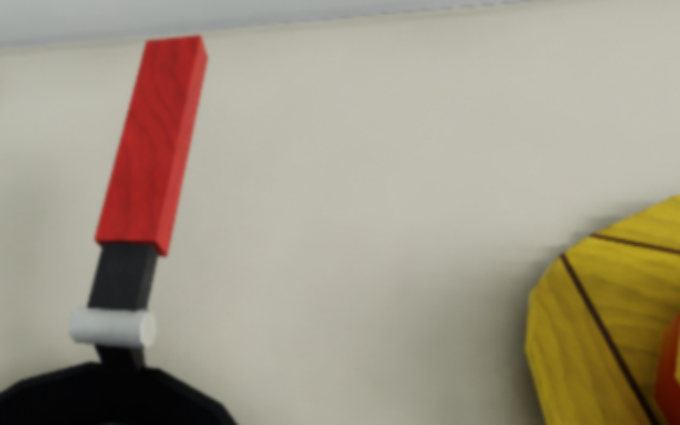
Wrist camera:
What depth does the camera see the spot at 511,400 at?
The camera is 5.6 inches from the spot at 511,400.

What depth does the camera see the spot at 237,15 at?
The camera is 11.3 inches from the spot at 237,15.

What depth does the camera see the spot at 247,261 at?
The camera is 6.9 inches from the spot at 247,261.

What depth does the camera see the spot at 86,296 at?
The camera is 6.5 inches from the spot at 86,296.

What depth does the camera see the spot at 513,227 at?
The camera is 7.3 inches from the spot at 513,227.

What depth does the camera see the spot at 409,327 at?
The camera is 6.2 inches from the spot at 409,327.

